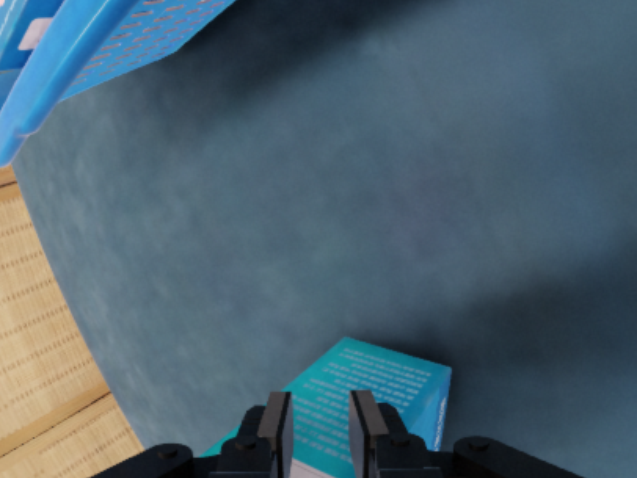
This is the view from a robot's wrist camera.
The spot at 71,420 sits 83.5 centimeters from the camera.
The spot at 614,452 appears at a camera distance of 15.5 centimeters.
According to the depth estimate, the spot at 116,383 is 38.5 centimeters from the camera.
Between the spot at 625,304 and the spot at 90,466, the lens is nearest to the spot at 625,304.
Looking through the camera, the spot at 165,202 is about 26.2 centimeters away.
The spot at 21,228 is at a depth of 83.4 centimeters.
